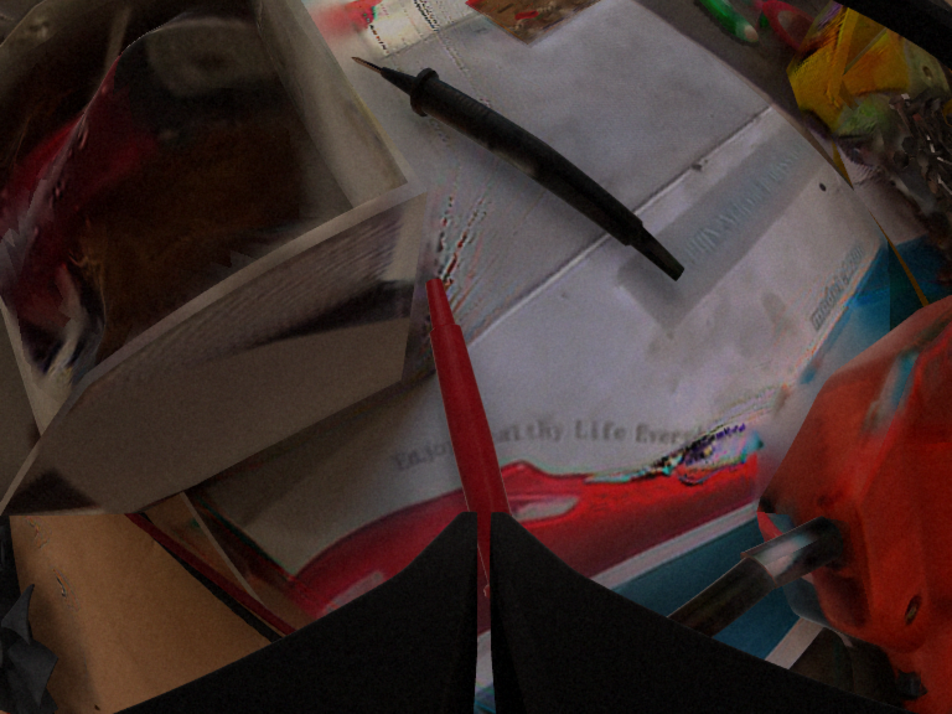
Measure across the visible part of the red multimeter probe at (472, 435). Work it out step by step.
Actual span ≈ 1.1 cm
Endpoints: (451, 440), (490, 432)
Span in the image = √((490 − 451)² + (440 − 432)²) = 40 px
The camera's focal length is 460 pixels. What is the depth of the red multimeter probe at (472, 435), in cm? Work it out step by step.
Depth = focal length × actual span / span in the image = 460 × 1.1 / 40 = 12.7 cm
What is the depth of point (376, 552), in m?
0.123
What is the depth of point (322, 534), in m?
0.124
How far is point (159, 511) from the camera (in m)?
0.120
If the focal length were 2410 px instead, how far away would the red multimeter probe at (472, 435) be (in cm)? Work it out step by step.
Depth = focal length × actual span / span in the image = 2410 × 1.1 / 40 = 66.3 cm
